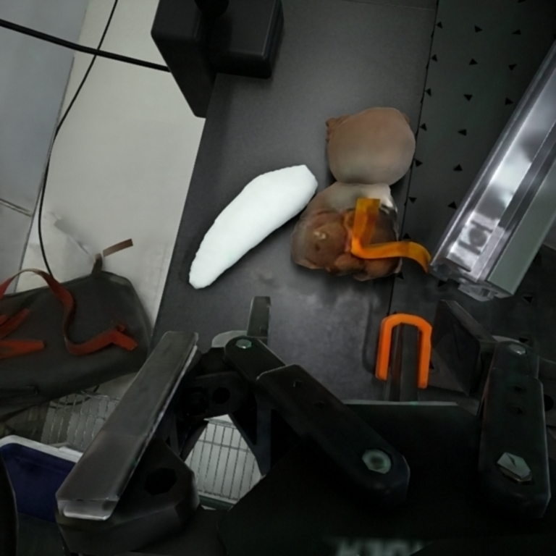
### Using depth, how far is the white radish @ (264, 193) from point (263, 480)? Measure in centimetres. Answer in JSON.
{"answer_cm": 19.2}

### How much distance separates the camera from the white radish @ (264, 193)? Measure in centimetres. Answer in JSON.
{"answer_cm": 24.4}

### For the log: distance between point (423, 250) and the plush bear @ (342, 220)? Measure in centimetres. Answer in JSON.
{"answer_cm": 4.9}

